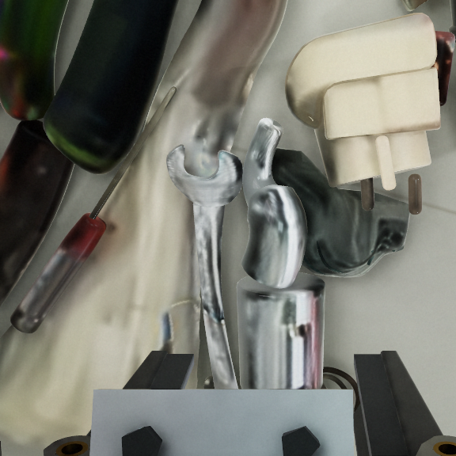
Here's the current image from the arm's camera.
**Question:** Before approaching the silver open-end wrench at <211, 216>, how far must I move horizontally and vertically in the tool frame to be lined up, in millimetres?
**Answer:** left 25, up 37

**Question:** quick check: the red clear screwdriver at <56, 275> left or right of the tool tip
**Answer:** left

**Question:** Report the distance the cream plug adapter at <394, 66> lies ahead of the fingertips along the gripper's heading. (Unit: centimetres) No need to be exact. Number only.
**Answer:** 4

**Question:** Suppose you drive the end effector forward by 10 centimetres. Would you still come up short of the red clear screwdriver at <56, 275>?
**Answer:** no

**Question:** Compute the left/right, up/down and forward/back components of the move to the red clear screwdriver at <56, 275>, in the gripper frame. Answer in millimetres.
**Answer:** left 80, up 17, forward 55

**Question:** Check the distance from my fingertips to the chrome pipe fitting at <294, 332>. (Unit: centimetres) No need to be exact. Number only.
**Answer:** 5

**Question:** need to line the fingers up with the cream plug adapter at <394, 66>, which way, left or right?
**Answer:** right

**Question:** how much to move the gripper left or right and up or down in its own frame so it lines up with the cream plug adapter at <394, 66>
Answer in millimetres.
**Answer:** right 36, up 89

